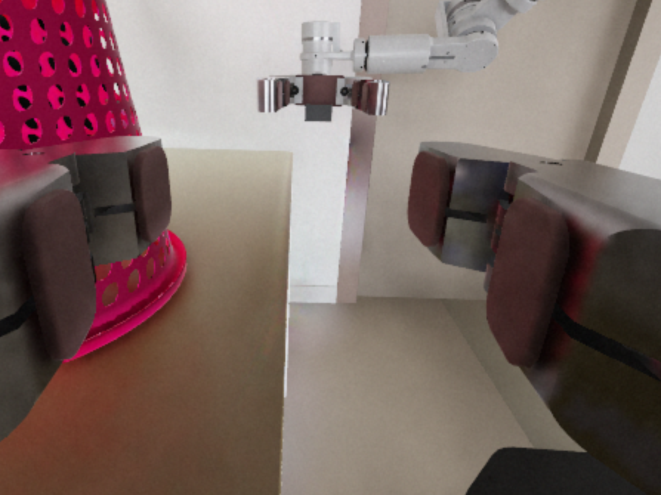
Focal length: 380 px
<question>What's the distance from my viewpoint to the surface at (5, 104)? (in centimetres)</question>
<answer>Roughly 19.4 centimetres from the viewpoint.</answer>
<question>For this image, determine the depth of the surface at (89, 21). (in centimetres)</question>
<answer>23.4 centimetres from the camera.</answer>
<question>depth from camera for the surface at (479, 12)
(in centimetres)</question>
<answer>Roughly 76.6 centimetres from the viewpoint.</answer>
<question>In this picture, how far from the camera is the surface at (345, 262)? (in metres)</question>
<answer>I'd say 1.616 metres.</answer>
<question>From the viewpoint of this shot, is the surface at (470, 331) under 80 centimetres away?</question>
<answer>no</answer>
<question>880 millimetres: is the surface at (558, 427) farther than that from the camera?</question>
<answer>yes</answer>
